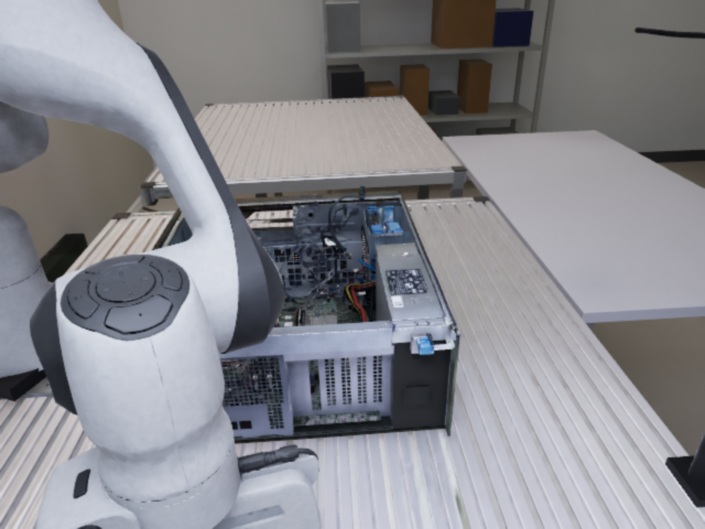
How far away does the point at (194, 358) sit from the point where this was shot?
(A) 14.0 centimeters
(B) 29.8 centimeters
B

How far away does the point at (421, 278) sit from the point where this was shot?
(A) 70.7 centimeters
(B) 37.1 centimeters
A

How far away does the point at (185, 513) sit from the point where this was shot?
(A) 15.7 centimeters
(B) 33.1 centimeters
B

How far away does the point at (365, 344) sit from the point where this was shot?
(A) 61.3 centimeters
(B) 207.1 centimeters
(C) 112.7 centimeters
A

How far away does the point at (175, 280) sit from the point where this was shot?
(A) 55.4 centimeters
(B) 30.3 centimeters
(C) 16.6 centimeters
B

